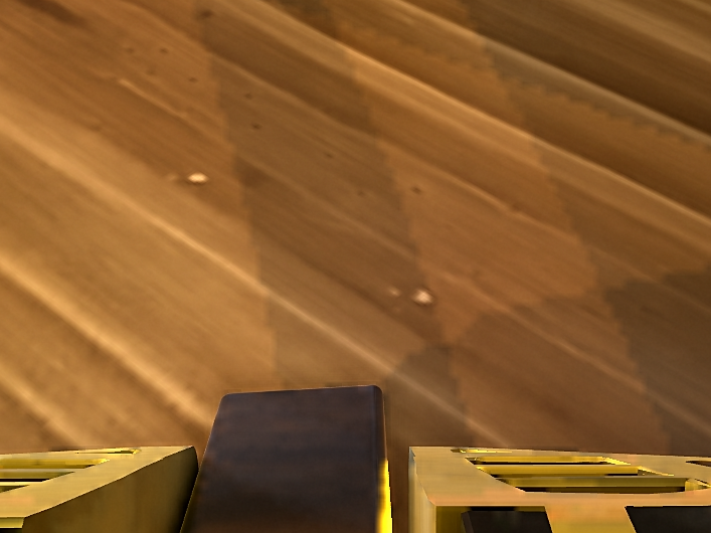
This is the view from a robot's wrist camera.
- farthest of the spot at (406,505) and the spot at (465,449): The spot at (406,505)
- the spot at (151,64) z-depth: 18.8 cm
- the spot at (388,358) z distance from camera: 14.2 cm
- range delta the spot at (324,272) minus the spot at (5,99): -2.9 cm
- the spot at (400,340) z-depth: 14.4 cm
